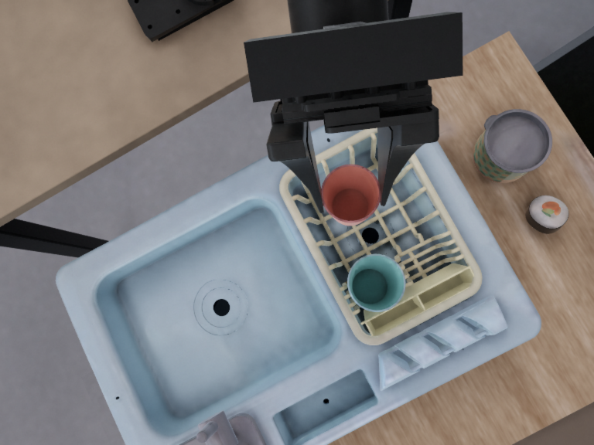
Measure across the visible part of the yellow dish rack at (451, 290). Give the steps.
Physical size ≈ 13.0 cm
Edges: (317, 266), (441, 200)
Size in pixels = √((441 − 317)² + (266 − 200)²) = 140 px
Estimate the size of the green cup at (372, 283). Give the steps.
Physical size ≈ 5.1 cm
Edges: (347, 283), (406, 283)
Size in pixels = 406 − 347 = 59 px
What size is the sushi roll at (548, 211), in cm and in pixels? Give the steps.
Physical size ≈ 4.0 cm
Edges: (533, 227), (560, 200)
Size in pixels = √((560 − 533)² + (227 − 200)²) = 38 px
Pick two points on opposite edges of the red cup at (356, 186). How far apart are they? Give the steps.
Physical size ≈ 4.4 cm
Edges: (329, 214), (371, 172)
Size in pixels = √((371 − 329)² + (214 − 172)²) = 59 px
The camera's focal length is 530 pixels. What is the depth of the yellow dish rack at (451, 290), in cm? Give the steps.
Depth = focal length × physical size ÷ size in pixels = 530 × 13.0 ÷ 140 = 49.2 cm
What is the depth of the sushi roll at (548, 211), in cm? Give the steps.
Depth = focal length × physical size ÷ size in pixels = 530 × 4.0 ÷ 38 = 55.8 cm
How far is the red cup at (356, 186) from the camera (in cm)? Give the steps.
Depth = focal length × physical size ÷ size in pixels = 530 × 4.4 ÷ 59 = 39.5 cm
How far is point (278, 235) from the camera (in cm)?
56.2
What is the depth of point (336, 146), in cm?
50.7
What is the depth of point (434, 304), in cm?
48.5
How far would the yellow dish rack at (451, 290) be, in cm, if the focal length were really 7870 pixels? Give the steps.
Depth = focal length × physical size ÷ size in pixels = 7870 × 13.0 ÷ 140 = 730.8 cm
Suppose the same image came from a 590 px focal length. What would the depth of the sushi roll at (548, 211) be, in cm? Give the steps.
Depth = focal length × physical size ÷ size in pixels = 590 × 4.0 ÷ 38 = 62.1 cm
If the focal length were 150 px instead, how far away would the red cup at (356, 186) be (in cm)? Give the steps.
Depth = focal length × physical size ÷ size in pixels = 150 × 4.4 ÷ 59 = 11.2 cm
